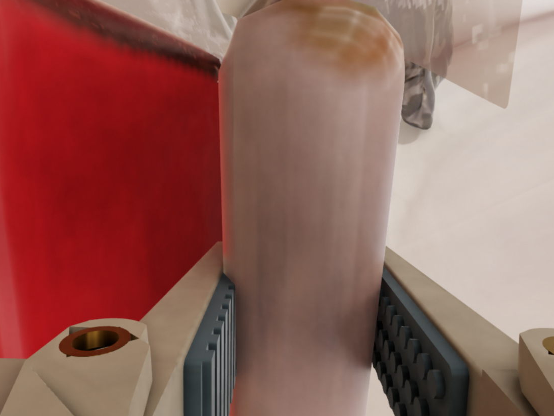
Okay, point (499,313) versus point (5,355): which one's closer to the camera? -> Point (5,355) is nearer the lens.
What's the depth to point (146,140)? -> Somewhere near 147 mm.
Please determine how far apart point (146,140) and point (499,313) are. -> Just about 287 mm.
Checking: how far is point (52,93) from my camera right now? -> Its depth is about 100 mm.
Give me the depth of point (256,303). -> I'd say 72 mm.
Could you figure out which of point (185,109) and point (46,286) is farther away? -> The more distant is point (185,109).
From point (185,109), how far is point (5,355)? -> Straight line: 114 mm.
